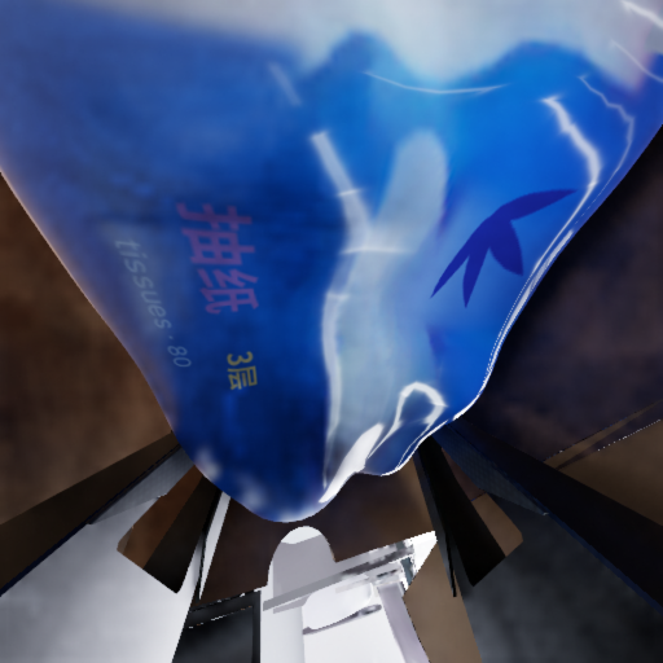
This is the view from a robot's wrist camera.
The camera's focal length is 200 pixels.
Looking at this photo, what's the depth of pixel (341, 522)? ~0.095 m
Quick one: depth of pixel (459, 304)? ~0.045 m
Is the camera more than 0.11 m away from pixel (343, 399)? no
